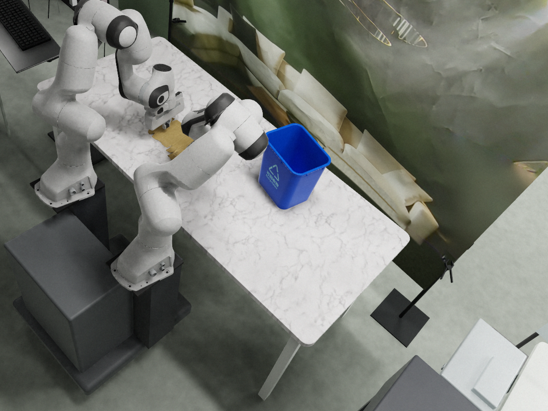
Query: Quick one: depth of the keyboard at pixel x=16, y=10?
Options: 730 cm | 132 cm | 233 cm | 412 cm
Result: 233 cm
Query: From where this photo was taken, how far away is the blue recycling bin at pixel x=281, y=172?
Options: 194 cm | 396 cm | 810 cm
Result: 194 cm
Query: Of the spot at pixel x=257, y=305 and the spot at pixel x=335, y=212, which sits deeper in the scene?
Options: the spot at pixel x=257, y=305 | the spot at pixel x=335, y=212
Result: the spot at pixel x=257, y=305
Query: Nearer to camera: the spot at pixel x=164, y=321, or the spot at pixel x=307, y=350?
Options: the spot at pixel x=164, y=321 | the spot at pixel x=307, y=350
Result: the spot at pixel x=164, y=321
Query: Please compute the straight-line distance between the spot at pixel x=265, y=404 and the blue recycling bin at pixel x=281, y=172.
Options: 109 cm | 218 cm
Result: 109 cm
